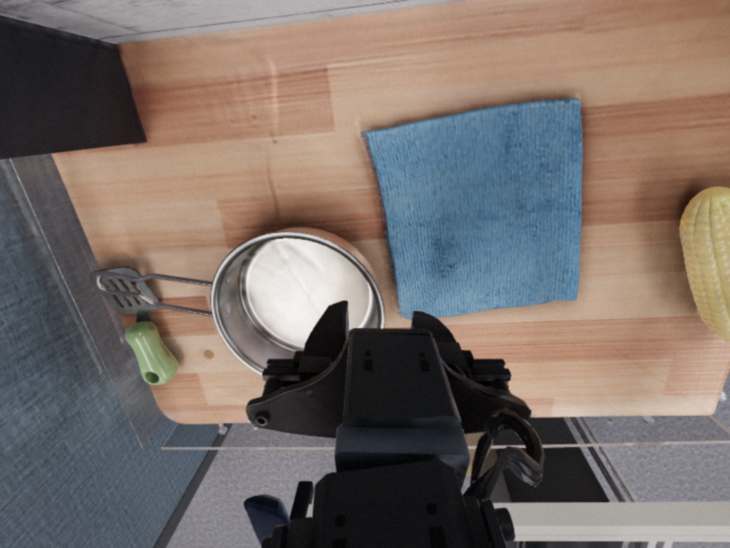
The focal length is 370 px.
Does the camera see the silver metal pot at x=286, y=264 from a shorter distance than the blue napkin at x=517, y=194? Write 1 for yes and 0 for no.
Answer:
0
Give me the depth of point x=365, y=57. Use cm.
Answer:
Approximately 18 cm
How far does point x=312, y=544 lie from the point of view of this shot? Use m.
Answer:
Approximately 0.07 m
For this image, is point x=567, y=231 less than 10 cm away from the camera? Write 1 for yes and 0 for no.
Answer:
0
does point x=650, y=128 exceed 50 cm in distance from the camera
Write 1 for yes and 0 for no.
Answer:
0
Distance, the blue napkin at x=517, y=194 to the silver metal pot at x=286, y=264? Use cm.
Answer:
Approximately 14 cm
